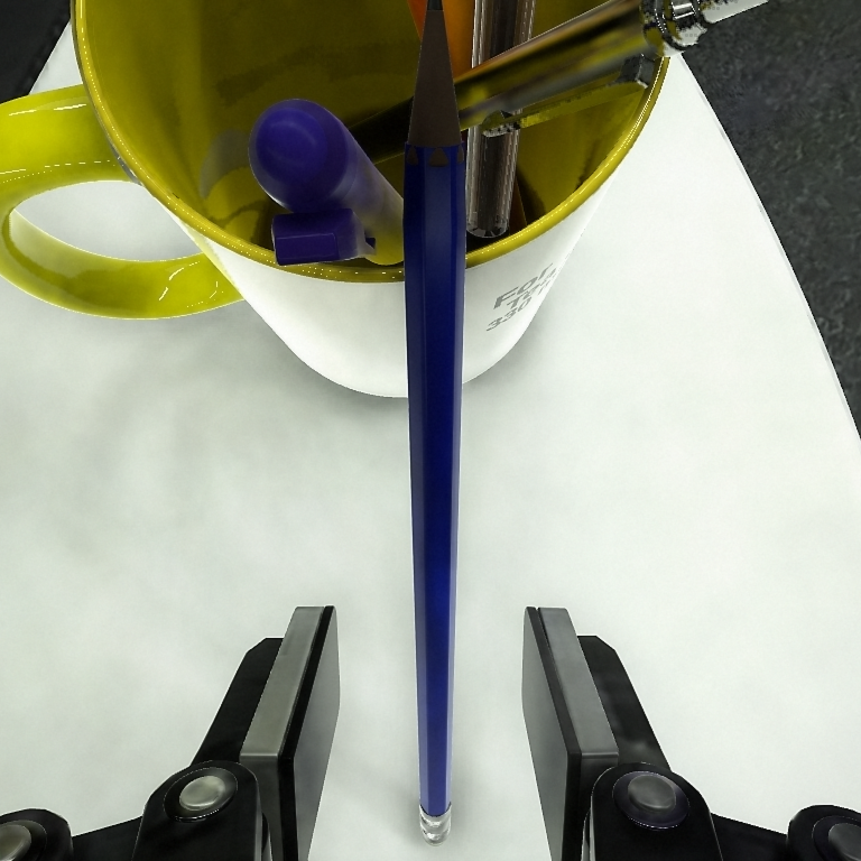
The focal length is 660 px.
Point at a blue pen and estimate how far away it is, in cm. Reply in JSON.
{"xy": [309, 147], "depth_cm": 4.7}
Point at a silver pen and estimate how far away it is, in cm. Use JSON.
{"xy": [553, 73], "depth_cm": 9.1}
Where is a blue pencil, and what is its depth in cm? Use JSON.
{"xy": [427, 238], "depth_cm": 7.2}
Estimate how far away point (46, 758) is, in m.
0.171
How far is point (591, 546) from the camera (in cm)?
17.6
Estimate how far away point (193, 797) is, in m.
0.069
